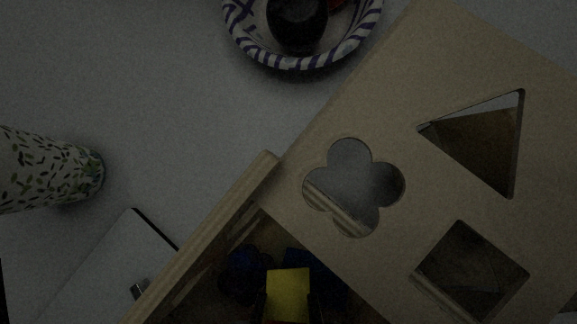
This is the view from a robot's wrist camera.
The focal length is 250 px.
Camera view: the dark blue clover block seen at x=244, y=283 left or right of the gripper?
left

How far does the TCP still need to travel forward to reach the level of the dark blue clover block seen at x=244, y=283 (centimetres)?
5.0

